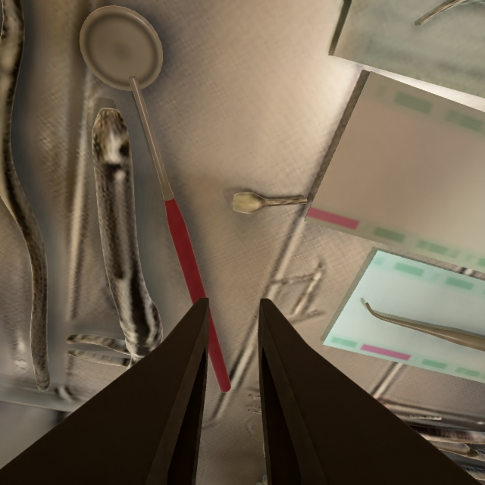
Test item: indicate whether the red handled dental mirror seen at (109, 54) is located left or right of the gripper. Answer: Left.
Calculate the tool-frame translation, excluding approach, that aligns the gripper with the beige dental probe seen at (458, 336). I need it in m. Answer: Right: 0.090 meters; down: 0.029 meters.
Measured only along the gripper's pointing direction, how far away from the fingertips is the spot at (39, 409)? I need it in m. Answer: About 0.021 meters.
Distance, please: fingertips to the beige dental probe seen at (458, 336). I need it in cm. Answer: About 9.6 centimeters.
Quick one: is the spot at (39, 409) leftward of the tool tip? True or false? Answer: True.
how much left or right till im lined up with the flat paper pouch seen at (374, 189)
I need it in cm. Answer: Right: 4.6 centimeters.
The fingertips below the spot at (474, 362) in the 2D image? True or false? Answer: False.
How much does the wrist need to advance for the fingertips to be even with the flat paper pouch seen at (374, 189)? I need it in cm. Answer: About 2.3 centimeters.
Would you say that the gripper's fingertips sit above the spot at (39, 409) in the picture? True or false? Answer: True.
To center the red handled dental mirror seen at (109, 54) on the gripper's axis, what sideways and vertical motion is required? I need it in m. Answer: Left: 0.032 meters; up: 0.072 meters.
